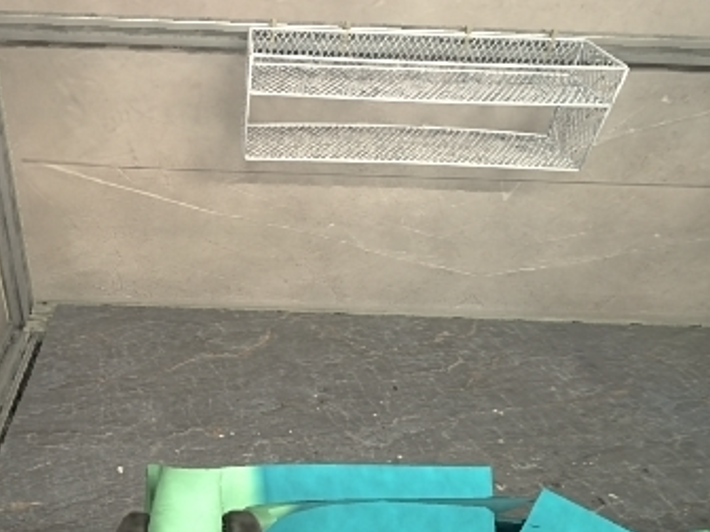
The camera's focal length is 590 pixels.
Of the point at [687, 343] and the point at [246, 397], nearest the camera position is the point at [246, 397].
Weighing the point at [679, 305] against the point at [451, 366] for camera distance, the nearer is the point at [451, 366].
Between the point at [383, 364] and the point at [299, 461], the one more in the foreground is the point at [299, 461].
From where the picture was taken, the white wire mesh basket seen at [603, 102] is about 0.79 meters away.
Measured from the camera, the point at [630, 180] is 1.00 meters away.
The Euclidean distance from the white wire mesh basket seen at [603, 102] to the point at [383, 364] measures 0.42 meters.
